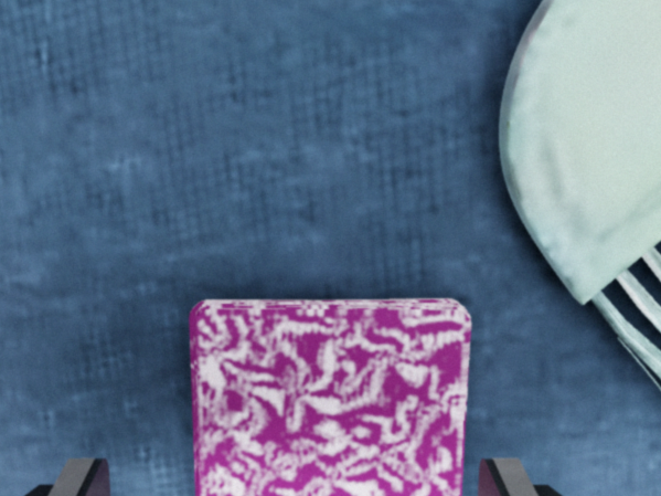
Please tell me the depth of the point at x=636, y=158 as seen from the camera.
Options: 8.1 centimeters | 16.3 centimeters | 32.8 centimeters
16.3 centimeters
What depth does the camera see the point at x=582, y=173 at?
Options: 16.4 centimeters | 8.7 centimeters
16.4 centimeters
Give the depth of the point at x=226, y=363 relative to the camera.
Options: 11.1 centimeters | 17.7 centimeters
17.7 centimeters
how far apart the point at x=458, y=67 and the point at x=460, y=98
0.6 centimeters.
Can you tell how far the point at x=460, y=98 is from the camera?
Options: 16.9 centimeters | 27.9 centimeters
16.9 centimeters
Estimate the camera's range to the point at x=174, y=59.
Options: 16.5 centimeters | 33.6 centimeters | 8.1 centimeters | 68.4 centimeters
16.5 centimeters
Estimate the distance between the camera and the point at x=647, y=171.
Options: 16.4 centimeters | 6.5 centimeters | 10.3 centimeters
16.4 centimeters
